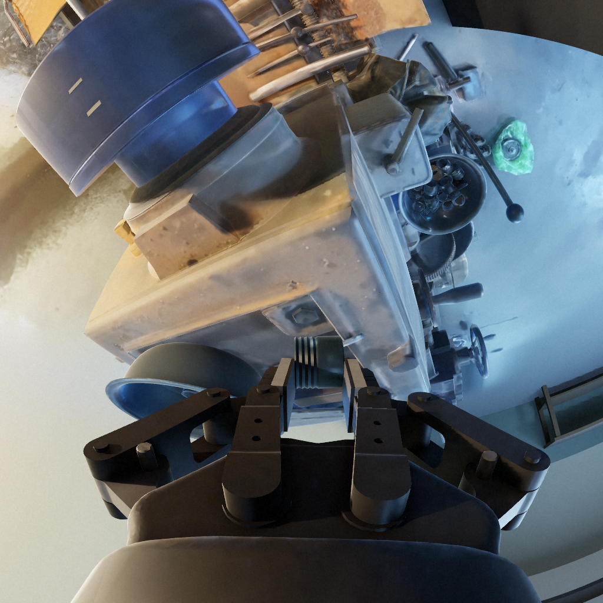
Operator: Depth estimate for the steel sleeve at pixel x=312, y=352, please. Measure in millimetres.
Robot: Looks like 150 mm.
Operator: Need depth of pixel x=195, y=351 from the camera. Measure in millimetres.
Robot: 269 mm, roughly.
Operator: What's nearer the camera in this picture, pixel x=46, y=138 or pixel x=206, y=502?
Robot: I'd say pixel x=206, y=502.
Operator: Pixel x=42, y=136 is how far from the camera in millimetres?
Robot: About 135 mm from the camera.
